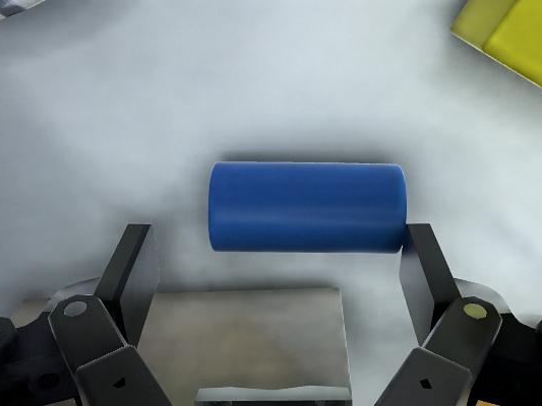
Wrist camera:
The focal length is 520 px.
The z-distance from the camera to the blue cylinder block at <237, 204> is 0.161 metres.
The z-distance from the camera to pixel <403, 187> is 0.161 metres.
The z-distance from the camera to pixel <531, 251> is 0.197 metres.
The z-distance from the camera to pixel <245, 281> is 0.211 metres.
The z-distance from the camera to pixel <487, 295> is 0.132 metres.
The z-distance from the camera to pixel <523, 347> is 0.116 metres.
